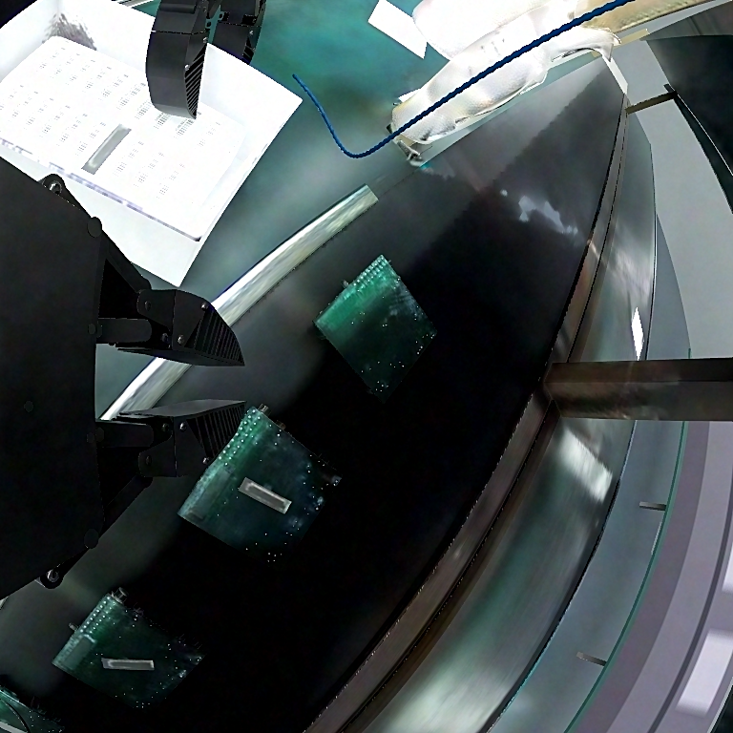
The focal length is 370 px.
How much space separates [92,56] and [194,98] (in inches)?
4.07

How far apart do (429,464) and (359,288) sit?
18.7 centimetres

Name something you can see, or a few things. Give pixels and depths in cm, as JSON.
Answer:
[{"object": "white paper", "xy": [394, 27], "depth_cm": 36.5}, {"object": "green circuit board", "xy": [100, 635], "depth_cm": 16.0}, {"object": "white label sheet", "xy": [63, 91], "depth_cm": 13.1}]

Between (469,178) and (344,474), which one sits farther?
(469,178)

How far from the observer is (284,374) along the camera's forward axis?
279mm

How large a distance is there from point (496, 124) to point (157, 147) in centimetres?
53.1

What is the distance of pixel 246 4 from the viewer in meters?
0.152

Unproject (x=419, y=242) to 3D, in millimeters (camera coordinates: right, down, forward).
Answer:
(55, -128, 366)

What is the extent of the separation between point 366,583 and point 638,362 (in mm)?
408

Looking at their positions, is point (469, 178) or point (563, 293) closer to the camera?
point (469, 178)

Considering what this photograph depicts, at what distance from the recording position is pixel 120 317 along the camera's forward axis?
101 millimetres

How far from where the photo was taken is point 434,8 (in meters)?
0.205

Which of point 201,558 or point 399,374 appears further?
point 399,374

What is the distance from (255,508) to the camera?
236 millimetres

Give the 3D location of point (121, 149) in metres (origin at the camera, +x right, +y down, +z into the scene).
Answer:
(-0.149, -0.132, 0.161)

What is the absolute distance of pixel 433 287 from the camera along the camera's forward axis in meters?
0.373

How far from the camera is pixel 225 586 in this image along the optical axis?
0.238 metres

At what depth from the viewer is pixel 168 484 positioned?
0.736 ft
